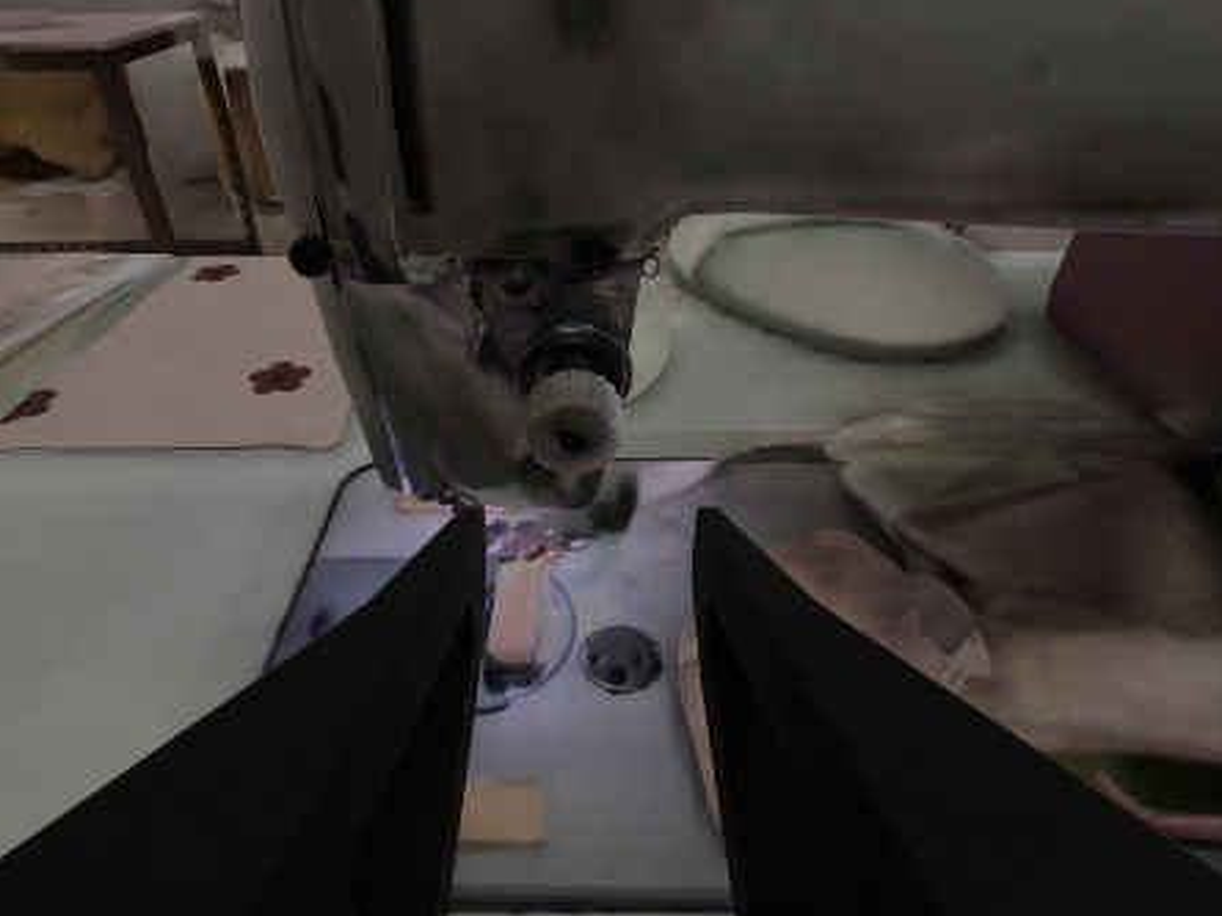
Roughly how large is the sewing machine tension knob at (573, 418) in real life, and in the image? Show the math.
Physical size ≈ 2.0 cm
Endpoints: (573, 366), (573, 474)
Size in pixels = 474 - 366 = 108 px
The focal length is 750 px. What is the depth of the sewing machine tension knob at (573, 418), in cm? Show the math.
Distance = focal length * physical size / size in pixels = 750 * 2.0 / 108 = 13.9 cm
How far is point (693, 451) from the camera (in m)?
0.335
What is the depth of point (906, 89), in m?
0.126
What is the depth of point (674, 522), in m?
0.295
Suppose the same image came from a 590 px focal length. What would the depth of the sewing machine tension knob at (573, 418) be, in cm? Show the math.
Distance = focal length * physical size / size in pixels = 590 * 2.0 / 108 = 10.9 cm
